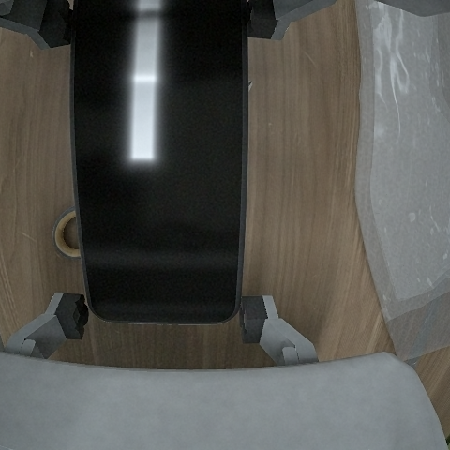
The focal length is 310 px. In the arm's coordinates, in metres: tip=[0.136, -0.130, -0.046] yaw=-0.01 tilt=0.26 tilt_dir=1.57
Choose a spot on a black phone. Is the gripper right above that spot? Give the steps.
Black phone: pixel (143, 176)
Spot straight below the gripper: (162, 300)
Offset right in the image ≈ -0.005 m
Offset up in the image ≈ 0.063 m
Image right, in the arm's axes = (cos(yaw), sin(yaw)) = (cos(-0.01), sin(-0.01)) = (1.000, -0.010)
Image up, in the arm's axes = (-sin(yaw), cos(yaw)) = (0.010, 1.000)
Move = offset right × image right + offset up × image up = -0.005 × (1.000, -0.010) + 0.063 × (0.010, 1.000) = (-0.004, 0.063) m
Target = tip + move = (0.136, -0.130) + (-0.004, 0.063) = (0.132, -0.067) m
Distance to move = √((-0.004)² + 0.063²) = 0.063 m
Lined up (within 0.02 m)? 0.063 ≥ 0.02, so no
